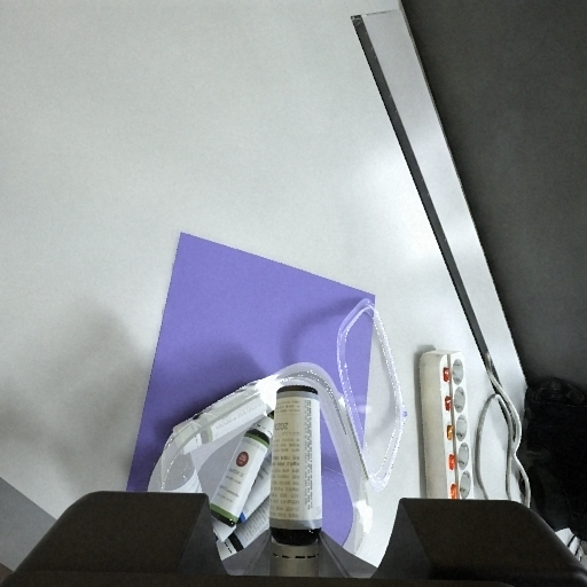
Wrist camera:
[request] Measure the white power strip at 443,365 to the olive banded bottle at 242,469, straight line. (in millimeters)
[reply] about 332 mm
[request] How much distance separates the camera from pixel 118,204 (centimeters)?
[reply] about 21.5 cm
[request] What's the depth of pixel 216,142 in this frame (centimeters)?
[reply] about 26.6 cm
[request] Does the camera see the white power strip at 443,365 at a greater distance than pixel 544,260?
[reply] no
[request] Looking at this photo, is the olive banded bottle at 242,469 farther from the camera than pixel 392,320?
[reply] no
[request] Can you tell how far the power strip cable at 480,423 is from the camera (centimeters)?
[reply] about 56.3 cm
